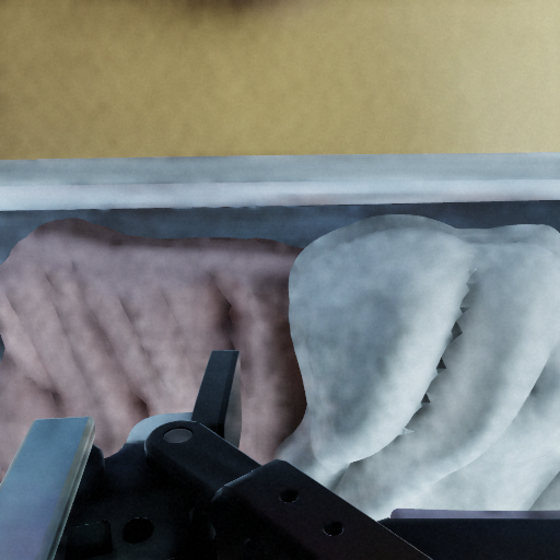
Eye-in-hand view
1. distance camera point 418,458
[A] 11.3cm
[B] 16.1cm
[B] 16.1cm
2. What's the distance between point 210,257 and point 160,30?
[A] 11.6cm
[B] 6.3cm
[A] 11.6cm
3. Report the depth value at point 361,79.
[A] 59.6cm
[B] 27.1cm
[B] 27.1cm
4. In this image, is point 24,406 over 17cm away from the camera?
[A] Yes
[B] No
[A] Yes
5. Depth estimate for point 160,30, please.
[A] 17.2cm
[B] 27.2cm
[B] 27.2cm
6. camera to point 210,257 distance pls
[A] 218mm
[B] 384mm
[A] 218mm
